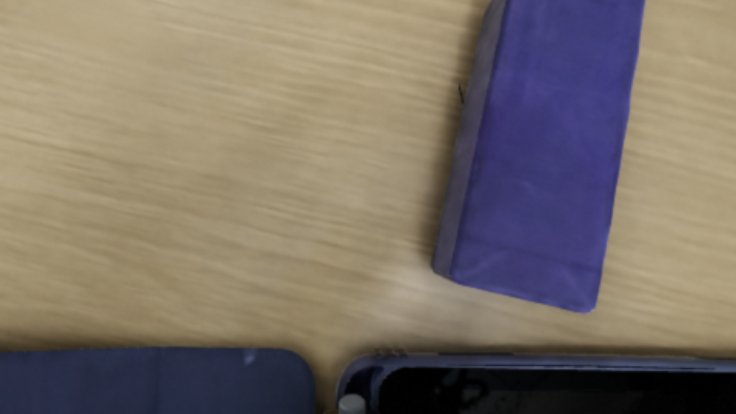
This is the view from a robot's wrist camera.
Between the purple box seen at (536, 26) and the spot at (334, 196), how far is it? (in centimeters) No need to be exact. about 10 centimeters
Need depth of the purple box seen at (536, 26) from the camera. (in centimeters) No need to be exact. about 11 centimeters
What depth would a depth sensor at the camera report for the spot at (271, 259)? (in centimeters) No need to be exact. about 13 centimeters
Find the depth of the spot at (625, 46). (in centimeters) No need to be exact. about 11 centimeters
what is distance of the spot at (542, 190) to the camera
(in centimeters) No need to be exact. about 11 centimeters
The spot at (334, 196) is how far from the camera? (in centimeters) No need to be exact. about 13 centimeters
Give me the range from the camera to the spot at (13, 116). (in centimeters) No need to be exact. about 13 centimeters
